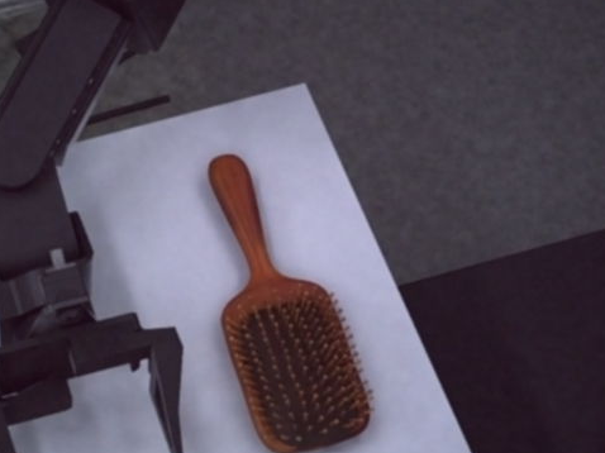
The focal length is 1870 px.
Prompt: Between the brown wooden hairbrush @ <290, 408> and the spot at <536, 237>, which is nearer the lens?
A: the brown wooden hairbrush @ <290, 408>
B: the spot at <536, 237>
Response: A

Prompt: Estimate depth: the spot at <355, 114>.
A: 152 cm
B: 232 cm
C: 100 cm
Response: B

Prompt: Tell me how far it is between the brown wooden hairbrush @ <290, 408> and the spot at <308, 99>.
A: 14 cm
B: 28 cm
C: 20 cm
D: 40 cm
Response: B

Prompt: Estimate the camera's range to the spot at <115, 161>.
A: 382 cm
B: 86 cm
C: 141 cm
D: 232 cm
Response: C

Prompt: How far does the spot at <327, 447> lie from the point of view of this shot?
A: 131 cm
B: 215 cm
Response: A

Prompt: Is the distance from the camera to the spot at <510, 300> greater than the distance to the spot at <380, 89>?
A: Yes
B: No
Response: B

